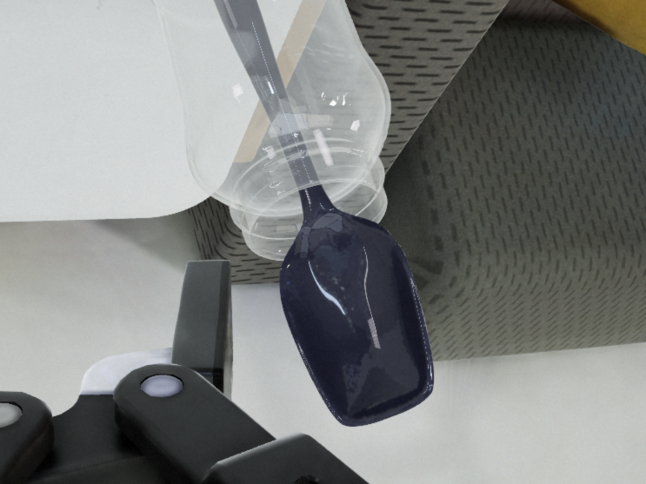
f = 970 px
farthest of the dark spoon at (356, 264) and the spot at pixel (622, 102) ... The spot at pixel (622, 102).
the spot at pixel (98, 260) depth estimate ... 870 mm.
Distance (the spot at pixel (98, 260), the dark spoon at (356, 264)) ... 518 mm.
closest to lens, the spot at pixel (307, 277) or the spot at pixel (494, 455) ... The spot at pixel (307, 277).
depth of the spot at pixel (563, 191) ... 858 mm.
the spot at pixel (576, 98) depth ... 909 mm.
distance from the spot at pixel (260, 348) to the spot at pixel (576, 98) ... 371 mm.
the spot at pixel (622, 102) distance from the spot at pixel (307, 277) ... 619 mm.
